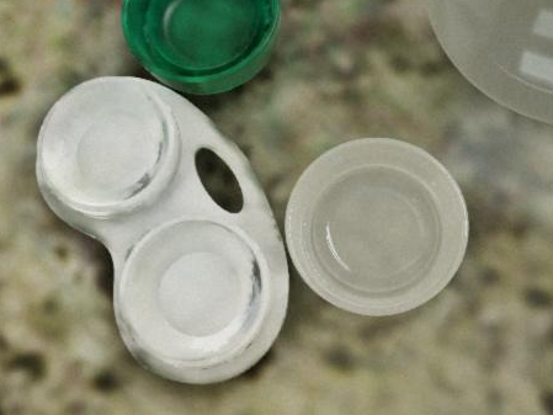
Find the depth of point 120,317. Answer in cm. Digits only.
14.7
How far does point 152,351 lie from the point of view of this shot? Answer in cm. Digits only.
13.9
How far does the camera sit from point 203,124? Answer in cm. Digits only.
15.4
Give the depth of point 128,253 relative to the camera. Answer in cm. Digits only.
15.0
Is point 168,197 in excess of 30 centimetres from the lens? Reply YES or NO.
NO.
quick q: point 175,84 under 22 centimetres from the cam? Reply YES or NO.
YES.
